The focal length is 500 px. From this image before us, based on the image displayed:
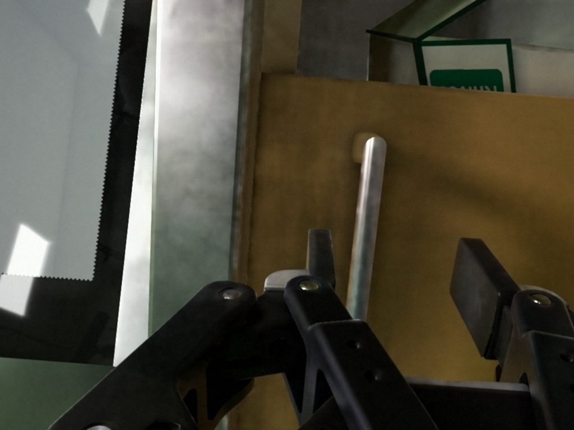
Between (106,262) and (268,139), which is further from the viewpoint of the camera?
(106,262)

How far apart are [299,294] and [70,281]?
310 mm

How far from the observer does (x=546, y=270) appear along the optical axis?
245mm

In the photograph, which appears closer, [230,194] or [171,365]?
[171,365]

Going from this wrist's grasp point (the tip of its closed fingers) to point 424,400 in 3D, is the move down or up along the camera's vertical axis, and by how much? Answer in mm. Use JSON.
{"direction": "down", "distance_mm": 19}

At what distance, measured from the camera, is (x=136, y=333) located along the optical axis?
14.71 inches

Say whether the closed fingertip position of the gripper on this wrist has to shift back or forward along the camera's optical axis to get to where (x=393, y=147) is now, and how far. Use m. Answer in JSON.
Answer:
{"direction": "forward", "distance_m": 0.065}

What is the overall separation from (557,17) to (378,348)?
40.0 cm

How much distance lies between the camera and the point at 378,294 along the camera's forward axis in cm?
24.8

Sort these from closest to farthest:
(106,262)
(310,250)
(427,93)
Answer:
(310,250) < (427,93) < (106,262)

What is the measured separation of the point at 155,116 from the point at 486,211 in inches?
6.26

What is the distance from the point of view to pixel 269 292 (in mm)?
129

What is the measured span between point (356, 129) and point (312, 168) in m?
0.03

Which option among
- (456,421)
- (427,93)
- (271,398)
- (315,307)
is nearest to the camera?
(456,421)

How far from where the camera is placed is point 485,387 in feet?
0.32

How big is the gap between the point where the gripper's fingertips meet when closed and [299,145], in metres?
0.09

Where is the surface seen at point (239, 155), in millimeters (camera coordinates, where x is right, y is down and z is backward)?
(-20, -25, -206)

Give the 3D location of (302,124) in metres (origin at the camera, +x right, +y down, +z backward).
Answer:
(0.007, -0.043, -0.232)

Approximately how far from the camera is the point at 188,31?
0.645 ft

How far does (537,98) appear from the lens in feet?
0.75

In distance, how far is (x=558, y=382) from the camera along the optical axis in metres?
0.09

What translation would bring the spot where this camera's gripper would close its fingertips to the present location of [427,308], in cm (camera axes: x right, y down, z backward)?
(3.5, 3.2, -7.9)

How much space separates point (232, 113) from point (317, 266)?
0.298ft

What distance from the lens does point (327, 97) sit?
230 mm

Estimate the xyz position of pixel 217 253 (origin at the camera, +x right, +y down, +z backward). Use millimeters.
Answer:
(-30, 17, -214)

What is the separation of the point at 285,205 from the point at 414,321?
8.8cm

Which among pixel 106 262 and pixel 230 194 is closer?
pixel 230 194
